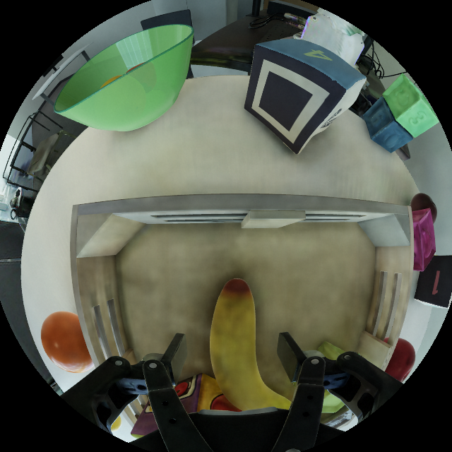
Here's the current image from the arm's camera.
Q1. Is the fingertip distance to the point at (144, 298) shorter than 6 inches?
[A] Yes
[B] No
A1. [A] Yes

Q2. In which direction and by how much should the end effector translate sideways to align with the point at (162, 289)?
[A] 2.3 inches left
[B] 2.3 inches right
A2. [A] 2.3 inches left

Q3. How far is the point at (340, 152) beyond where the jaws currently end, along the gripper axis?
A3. 0.7 inches.

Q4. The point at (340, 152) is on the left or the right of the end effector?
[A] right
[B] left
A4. [A] right

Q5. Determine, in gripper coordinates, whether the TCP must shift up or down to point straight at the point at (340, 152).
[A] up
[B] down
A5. [A] up

